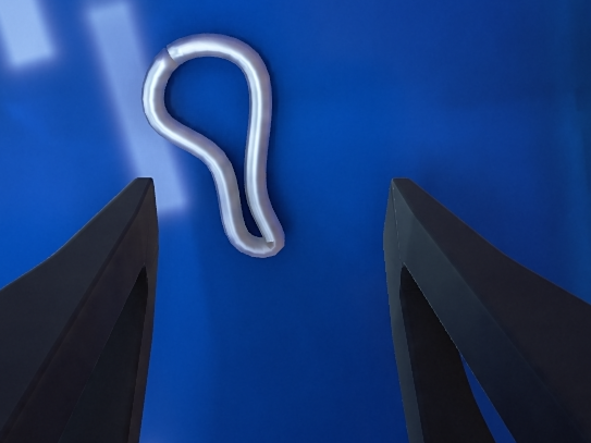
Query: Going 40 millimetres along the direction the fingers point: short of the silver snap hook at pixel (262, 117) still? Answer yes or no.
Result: No
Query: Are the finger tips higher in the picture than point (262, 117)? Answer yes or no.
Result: No
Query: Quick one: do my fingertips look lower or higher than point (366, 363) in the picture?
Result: Higher
